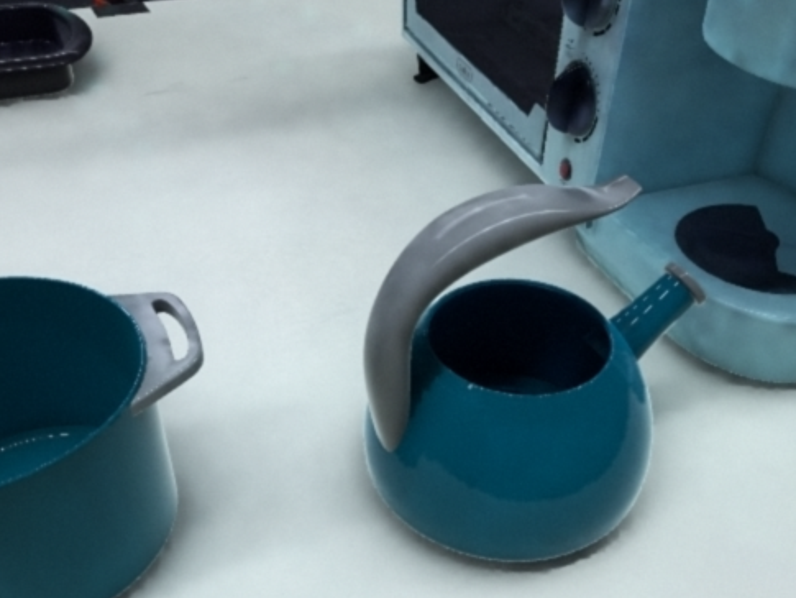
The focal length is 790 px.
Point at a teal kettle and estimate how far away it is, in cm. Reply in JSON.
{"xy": [512, 419], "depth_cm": 27.5}
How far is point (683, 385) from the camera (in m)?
0.391
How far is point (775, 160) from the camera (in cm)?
44.7
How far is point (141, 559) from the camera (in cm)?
29.1
